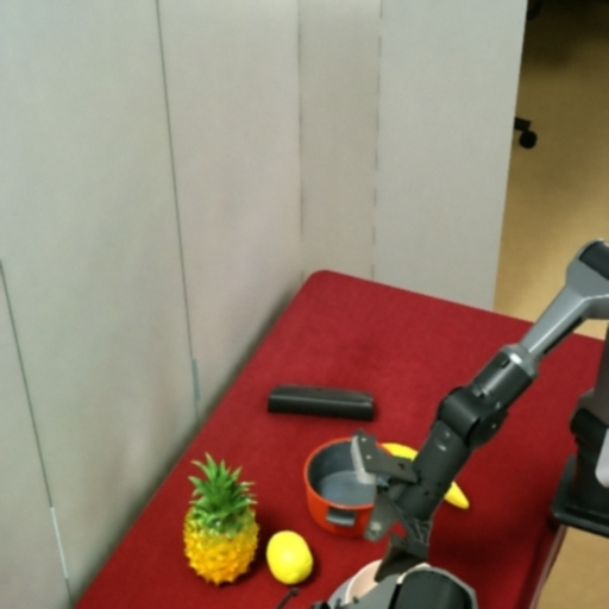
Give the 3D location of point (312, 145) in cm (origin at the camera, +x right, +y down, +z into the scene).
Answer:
(1.4, -28.9, 223.9)

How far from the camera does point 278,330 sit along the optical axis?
2.20 m

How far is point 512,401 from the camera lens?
59.06 inches

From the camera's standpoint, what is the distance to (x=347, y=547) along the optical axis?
1.81 meters

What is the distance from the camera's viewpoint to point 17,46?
1319 mm

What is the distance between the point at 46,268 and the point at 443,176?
4.699ft

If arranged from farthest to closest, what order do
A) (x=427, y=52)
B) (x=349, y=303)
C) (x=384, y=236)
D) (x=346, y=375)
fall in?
1. (x=384, y=236)
2. (x=427, y=52)
3. (x=349, y=303)
4. (x=346, y=375)

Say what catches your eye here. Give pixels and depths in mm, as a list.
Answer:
- black case [350,406]: 1996 mm
- yellow lemon [292,558]: 1723 mm
- pineapple [217,539]: 1693 mm

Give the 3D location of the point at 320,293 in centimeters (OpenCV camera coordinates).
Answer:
(3.0, -2.1, 227.6)

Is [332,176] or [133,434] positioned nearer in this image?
[133,434]

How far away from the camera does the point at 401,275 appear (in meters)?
2.86

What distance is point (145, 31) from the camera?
1572 mm

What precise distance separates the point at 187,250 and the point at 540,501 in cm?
66.0

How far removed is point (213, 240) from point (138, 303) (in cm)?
23.4

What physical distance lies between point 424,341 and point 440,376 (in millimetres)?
92

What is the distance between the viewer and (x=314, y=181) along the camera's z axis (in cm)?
229.9

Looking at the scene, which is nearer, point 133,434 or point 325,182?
point 133,434

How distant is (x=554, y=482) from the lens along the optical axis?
190.9cm
